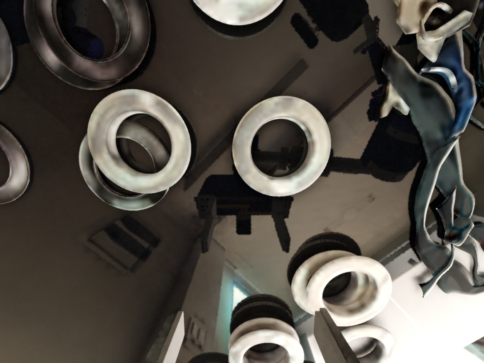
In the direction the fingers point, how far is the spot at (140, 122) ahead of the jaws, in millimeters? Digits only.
25
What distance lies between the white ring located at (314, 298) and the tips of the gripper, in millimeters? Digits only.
55
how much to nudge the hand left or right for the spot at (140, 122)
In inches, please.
left 2.9
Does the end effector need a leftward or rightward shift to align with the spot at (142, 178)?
left
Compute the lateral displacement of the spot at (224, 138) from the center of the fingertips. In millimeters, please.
left 17
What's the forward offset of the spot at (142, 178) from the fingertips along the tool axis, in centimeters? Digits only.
1.8
